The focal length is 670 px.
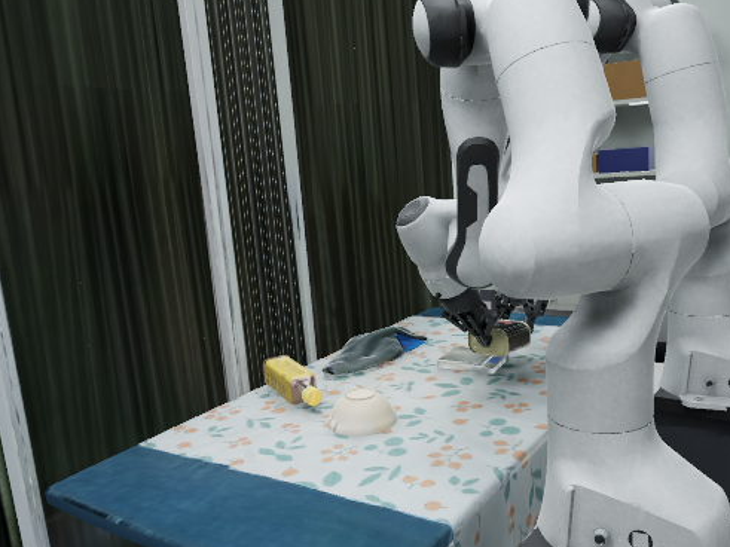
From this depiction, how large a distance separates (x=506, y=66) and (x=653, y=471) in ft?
1.458

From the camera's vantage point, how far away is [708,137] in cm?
100.2

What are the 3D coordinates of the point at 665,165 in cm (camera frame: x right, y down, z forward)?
(46.4, -16.6, 102.4)

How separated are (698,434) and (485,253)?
2.194ft

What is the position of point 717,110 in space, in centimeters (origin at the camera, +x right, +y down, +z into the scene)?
(53.9, -24.9, 101.3)

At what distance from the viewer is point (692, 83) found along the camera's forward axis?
3.320 feet

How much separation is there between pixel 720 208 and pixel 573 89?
0.450 m

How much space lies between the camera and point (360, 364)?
1430mm

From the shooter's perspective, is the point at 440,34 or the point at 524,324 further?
the point at 524,324

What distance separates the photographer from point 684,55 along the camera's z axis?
1011 mm

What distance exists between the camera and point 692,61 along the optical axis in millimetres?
1009

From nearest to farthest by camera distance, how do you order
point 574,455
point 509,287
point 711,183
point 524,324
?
point 509,287, point 574,455, point 711,183, point 524,324

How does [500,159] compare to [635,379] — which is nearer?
[635,379]

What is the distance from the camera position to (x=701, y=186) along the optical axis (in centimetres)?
96.4

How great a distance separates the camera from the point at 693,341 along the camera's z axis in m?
1.070

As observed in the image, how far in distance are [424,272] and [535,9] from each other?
1.859 ft

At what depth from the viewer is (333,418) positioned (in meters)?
1.129
